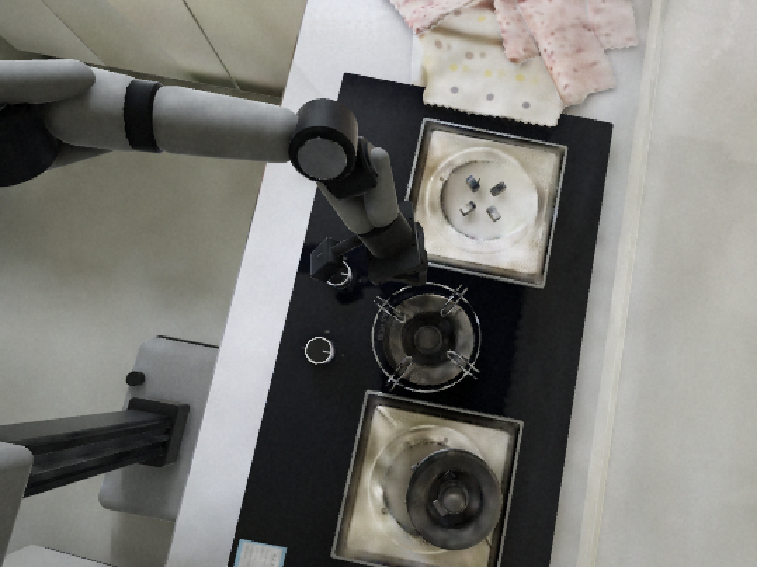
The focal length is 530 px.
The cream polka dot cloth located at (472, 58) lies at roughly 84 centimetres from the camera.
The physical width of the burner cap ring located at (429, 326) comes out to 12 centimetres.
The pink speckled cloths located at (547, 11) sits 83 centimetres from the camera.
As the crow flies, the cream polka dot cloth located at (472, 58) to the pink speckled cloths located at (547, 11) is 13 centimetres.
